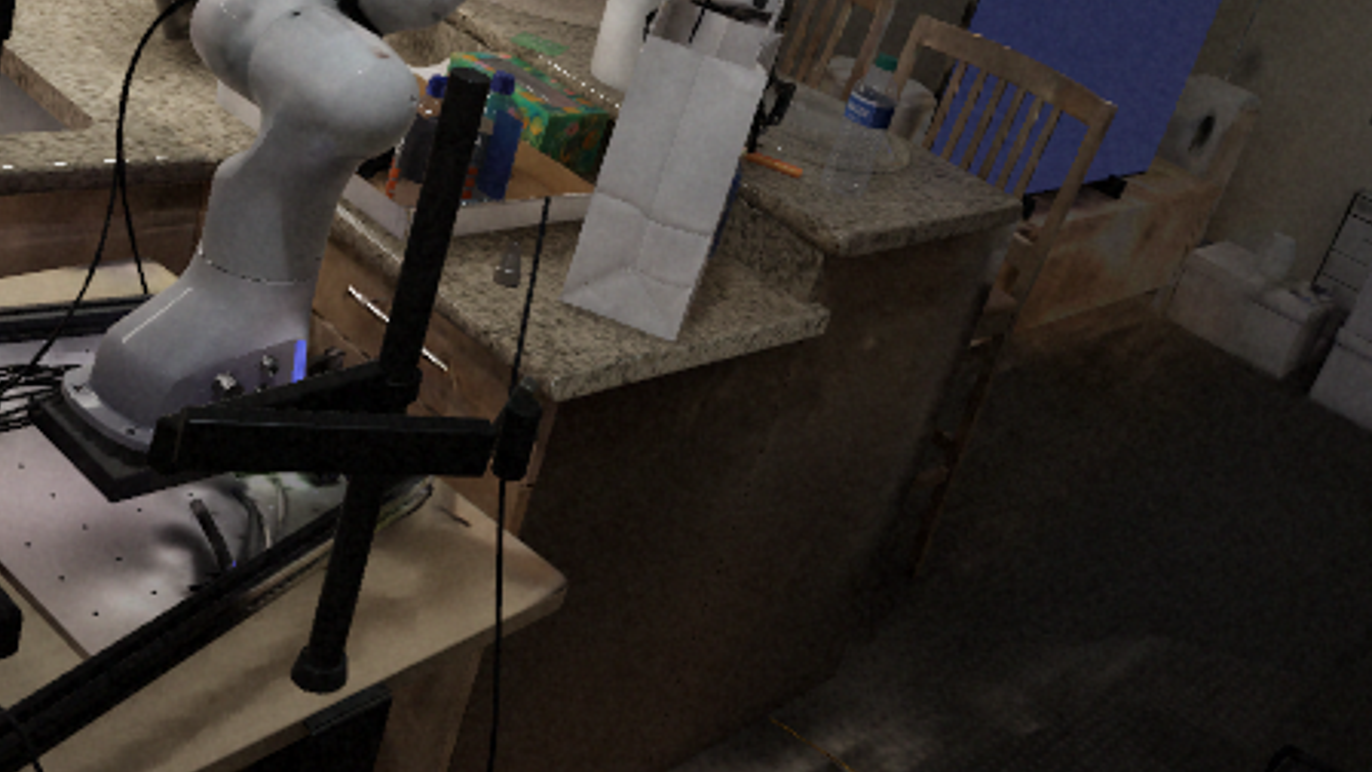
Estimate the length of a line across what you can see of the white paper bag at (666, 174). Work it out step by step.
True span ≈ 40.2 cm
Edges: (618, 321), (720, 15)
Span in pixels = sqrt((720 - 618)^2 + (321 - 15)^2) = 323 px
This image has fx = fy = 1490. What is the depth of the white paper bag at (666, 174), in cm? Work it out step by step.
Distance from the camera = focal length * true span / span in pixels = 1490 * 40.2 / 323 = 185.4 cm
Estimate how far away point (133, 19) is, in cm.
217.0
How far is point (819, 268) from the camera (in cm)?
196.2
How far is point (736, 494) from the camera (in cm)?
208.1
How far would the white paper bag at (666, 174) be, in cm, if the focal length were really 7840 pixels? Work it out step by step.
Distance from the camera = focal length * true span / span in pixels = 7840 * 40.2 / 323 = 975.8 cm
